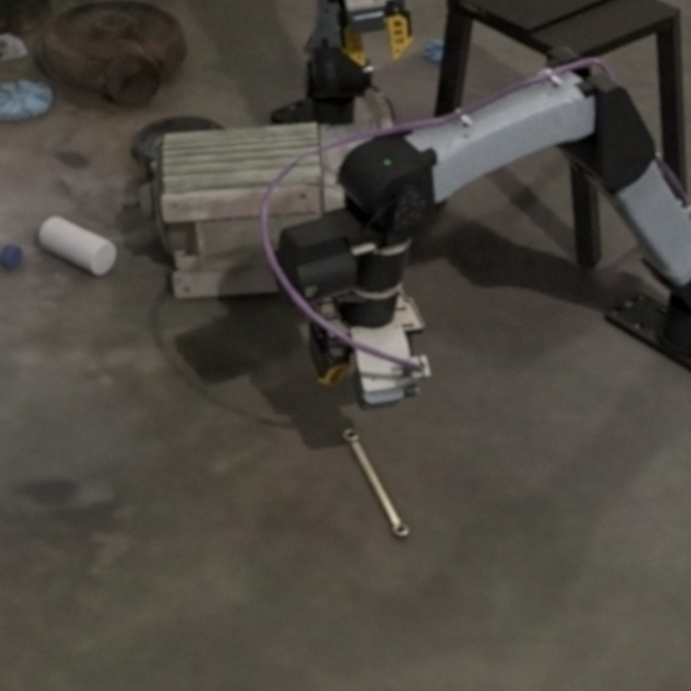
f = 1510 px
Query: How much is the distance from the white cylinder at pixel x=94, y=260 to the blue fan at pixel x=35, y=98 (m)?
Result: 0.46 m
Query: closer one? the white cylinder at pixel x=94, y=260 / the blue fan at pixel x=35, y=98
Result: the white cylinder
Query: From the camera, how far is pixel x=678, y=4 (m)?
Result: 2.51 m
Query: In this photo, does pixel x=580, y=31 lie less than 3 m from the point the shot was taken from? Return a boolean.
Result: true
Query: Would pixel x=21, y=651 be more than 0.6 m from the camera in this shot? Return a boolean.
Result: true
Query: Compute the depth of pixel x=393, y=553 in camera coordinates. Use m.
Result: 1.49 m
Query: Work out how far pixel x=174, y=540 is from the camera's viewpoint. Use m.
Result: 1.49 m
